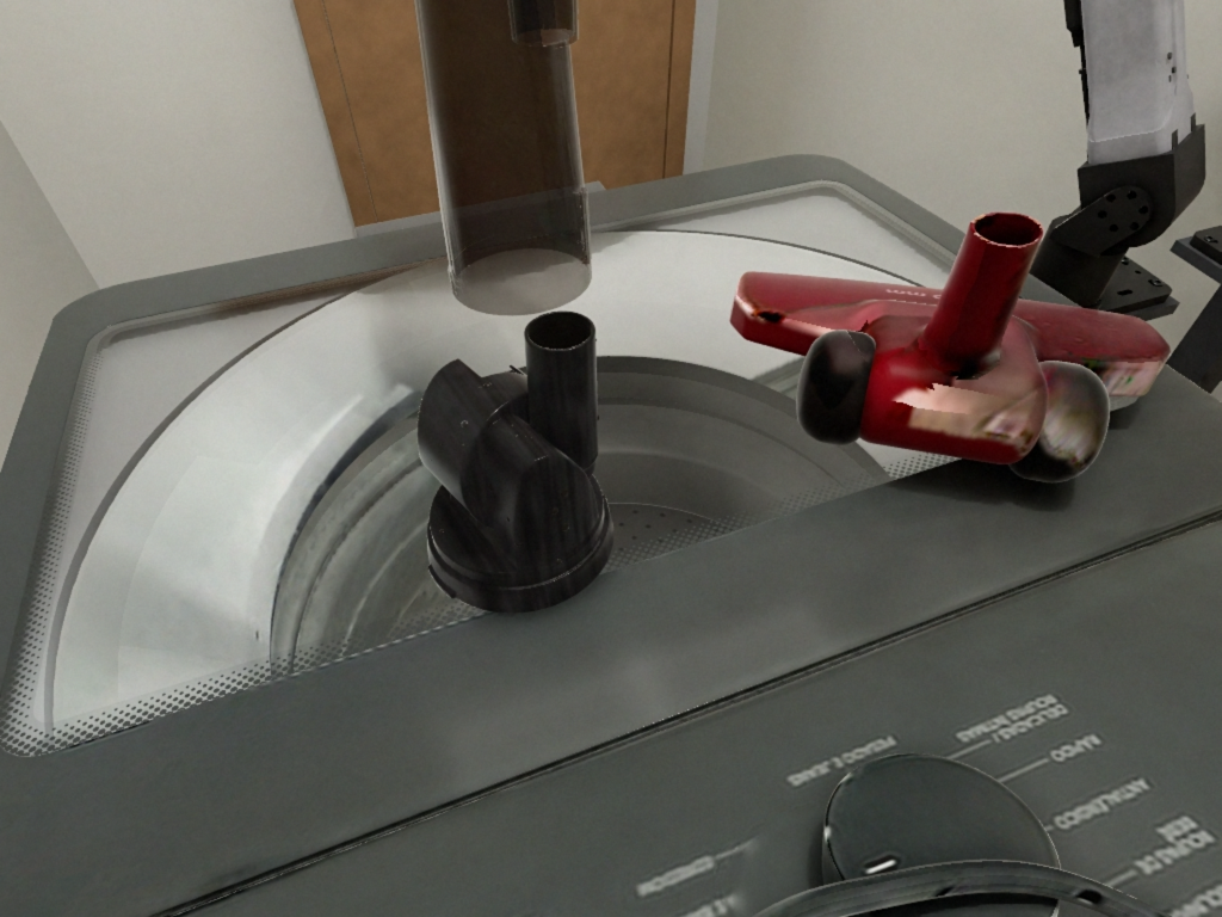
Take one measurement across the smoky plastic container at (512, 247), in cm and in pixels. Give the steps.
Physical span ~ 8.8 cm
Opposite edges: (434, 159), (580, 151)
Span in the image = sqrt((580 - 434)**2 + (159 - 151)**2) = 146 px
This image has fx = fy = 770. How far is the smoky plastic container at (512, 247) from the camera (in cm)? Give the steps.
Depth = focal length * physical span / span in the image = 770 * 8.8 / 146 = 46.4 cm
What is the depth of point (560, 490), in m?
0.302
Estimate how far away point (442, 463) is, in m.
0.312
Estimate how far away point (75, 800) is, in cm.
27.9
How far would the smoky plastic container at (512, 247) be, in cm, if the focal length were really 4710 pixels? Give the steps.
Depth = focal length * physical span / span in the image = 4710 * 8.8 / 146 = 283.9 cm
